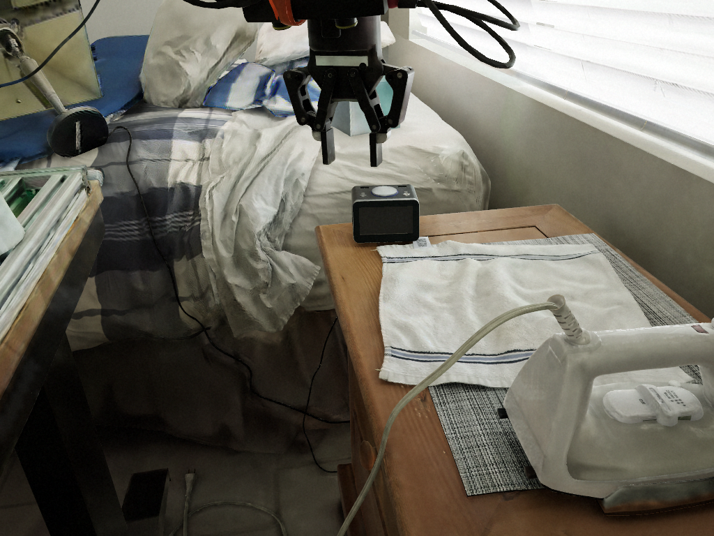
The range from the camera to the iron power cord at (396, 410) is 46 cm.
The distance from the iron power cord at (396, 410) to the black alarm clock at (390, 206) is 43 cm.
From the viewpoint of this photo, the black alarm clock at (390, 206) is 84 cm away.
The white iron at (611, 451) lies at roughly 42 cm from the camera.
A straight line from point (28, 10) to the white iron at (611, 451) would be 151 cm long.
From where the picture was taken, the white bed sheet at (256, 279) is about 109 cm away.
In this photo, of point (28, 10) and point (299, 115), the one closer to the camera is point (299, 115).
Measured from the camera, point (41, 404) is 60 cm away.
